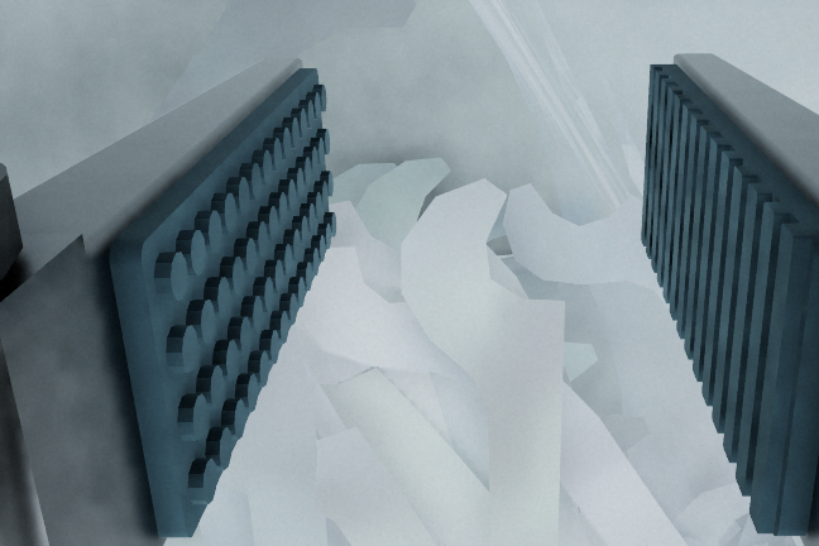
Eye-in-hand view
### In the approach direction, what's the distance between the fingertips and the spot at pixel (506, 225)?
~57 mm.

### Tell me if the spot at pixel (355, 522) is further right than the fingers. (yes/no)
No.

### After going 60 mm forward, am I still short of the spot at pixel (355, 522)? (yes/no)
No.

### Straight-line distance, gripper fingertips to the spot at pixel (523, 125)?
~97 mm.

### Is the spot at pixel (506, 225) higher or lower than the gripper's aim point in the wrist camera, and by what distance?
29 mm down.

### lateral delta fingertips to the spot at pixel (506, 225)
3 mm to the right.

